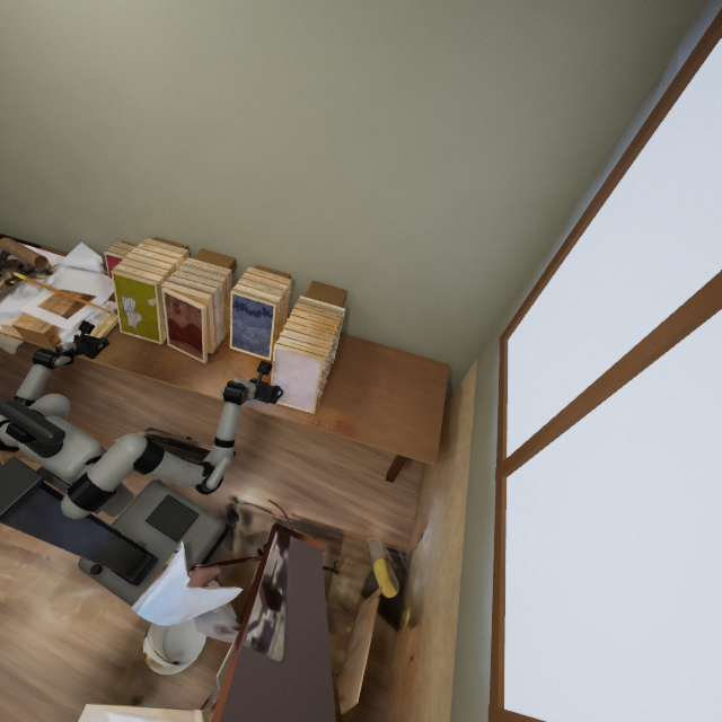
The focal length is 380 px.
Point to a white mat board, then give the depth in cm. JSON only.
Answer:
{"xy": [98, 290], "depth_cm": 178.2}

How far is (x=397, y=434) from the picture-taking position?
1.68 m

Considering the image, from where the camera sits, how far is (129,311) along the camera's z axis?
1.72m

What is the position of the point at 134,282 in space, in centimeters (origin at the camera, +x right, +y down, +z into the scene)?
(-96.7, -33.5, 163.0)

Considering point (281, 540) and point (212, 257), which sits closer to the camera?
point (281, 540)

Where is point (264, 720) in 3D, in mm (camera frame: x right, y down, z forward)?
(-257, 956, 1014)

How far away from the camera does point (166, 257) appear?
1.71 meters

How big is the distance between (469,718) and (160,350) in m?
1.73

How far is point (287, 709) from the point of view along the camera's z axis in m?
1.03

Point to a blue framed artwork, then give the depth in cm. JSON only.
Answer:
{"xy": [253, 340], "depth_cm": 176.8}

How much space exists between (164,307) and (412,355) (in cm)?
117.4

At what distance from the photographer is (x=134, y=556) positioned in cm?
160.4

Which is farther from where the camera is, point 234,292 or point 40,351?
point 234,292

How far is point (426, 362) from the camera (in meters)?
1.95

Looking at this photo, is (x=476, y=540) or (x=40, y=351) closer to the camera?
(x=476, y=540)

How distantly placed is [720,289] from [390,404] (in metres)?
1.30

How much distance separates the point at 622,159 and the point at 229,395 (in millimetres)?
1272

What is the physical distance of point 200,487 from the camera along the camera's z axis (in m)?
1.19

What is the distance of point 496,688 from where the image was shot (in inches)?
33.24

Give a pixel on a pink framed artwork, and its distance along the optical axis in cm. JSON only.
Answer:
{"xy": [292, 376], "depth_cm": 157.6}
